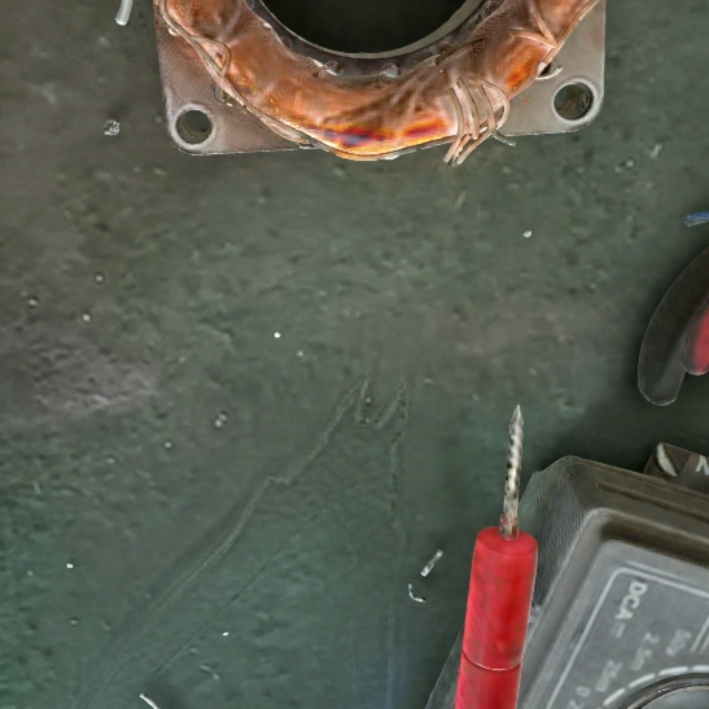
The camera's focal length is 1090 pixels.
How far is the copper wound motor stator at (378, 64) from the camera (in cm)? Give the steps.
Actual span ≈ 7.3 cm
Endpoints: (159, 64), (604, 64)
Span in the image = 604 - 159 = 445 px
Distance = focal length · actual span / span in the image = 1090 · 7.3 / 445 = 17.9 cm
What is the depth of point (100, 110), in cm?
22.3
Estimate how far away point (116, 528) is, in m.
0.255
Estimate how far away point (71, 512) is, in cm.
25.5
